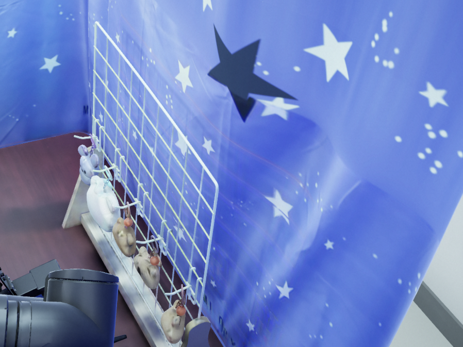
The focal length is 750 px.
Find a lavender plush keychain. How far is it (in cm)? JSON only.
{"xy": [86, 172], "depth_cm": 142.3}
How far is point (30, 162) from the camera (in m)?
1.700
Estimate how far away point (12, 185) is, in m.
1.636
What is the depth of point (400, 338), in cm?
238.4
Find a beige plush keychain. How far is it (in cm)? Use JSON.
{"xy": [150, 277], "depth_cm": 124.0}
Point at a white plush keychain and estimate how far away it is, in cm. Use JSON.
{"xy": [107, 217], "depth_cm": 134.2}
